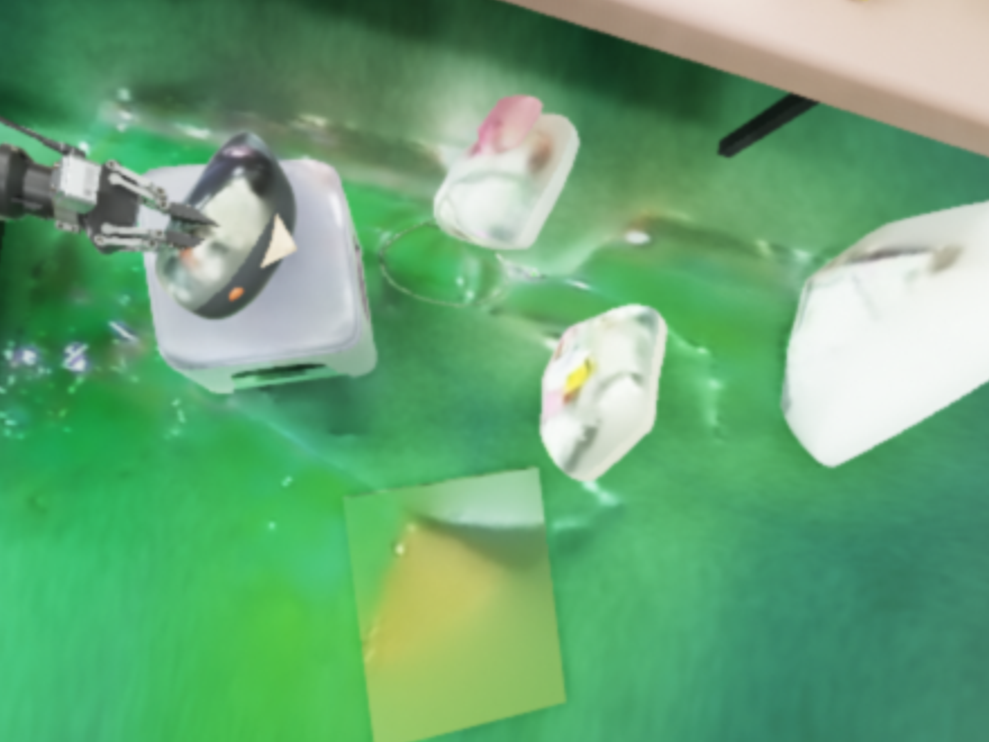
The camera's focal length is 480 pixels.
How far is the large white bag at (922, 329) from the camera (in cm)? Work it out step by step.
Physical span ≈ 45.5 cm
Edges: (868, 234), (961, 397)
Span in the image = √((961 - 868)² + (397 - 234)²) = 188 px
Depth = focal length · physical span / span in the image = 480 · 45.5 / 188 = 116.2 cm
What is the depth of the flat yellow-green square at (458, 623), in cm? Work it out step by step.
Physical span ≈ 60.6 cm
Edges: (440, 481), (471, 726)
Span in the image = √((471 - 440)² + (726 - 481)²) = 247 px
Depth = focal length · physical span / span in the image = 480 · 60.6 / 247 = 117.8 cm
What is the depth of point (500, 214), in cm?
102.5
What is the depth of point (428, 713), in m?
1.150
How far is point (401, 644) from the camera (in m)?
1.139
